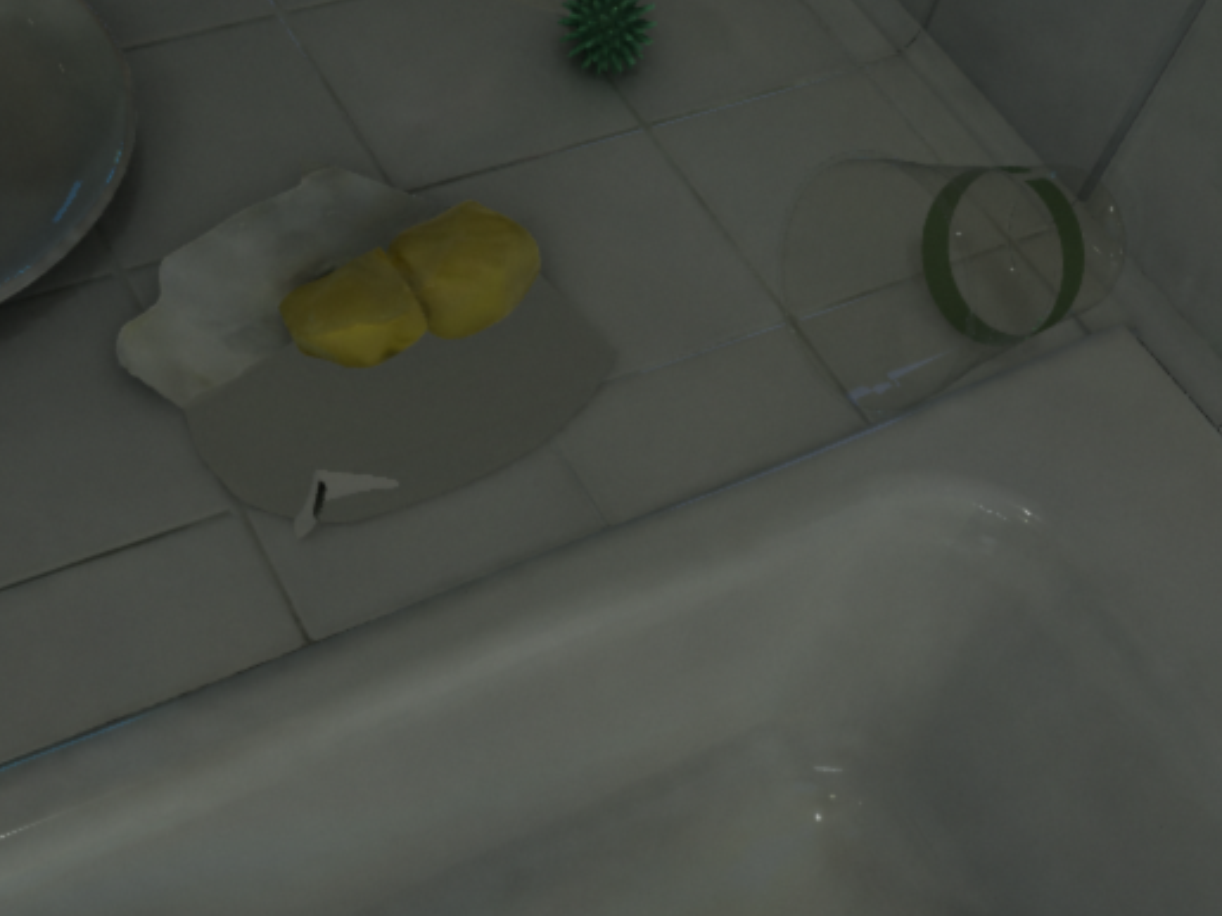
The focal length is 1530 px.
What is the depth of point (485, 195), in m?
0.599
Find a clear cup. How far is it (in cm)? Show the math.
Location: (879, 326)
Edge pixels: (776, 276), (1102, 300)
Apparent size = sqrt((1102 - 776)^2 + (300 - 276)^2) = 327 px
Real size: about 12.2 cm
Distance from the camera = focal length * real size / apparent size = 1530 * 12.2 / 327 = 57.1 cm
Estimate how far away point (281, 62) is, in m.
0.623
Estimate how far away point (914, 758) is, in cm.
66.3
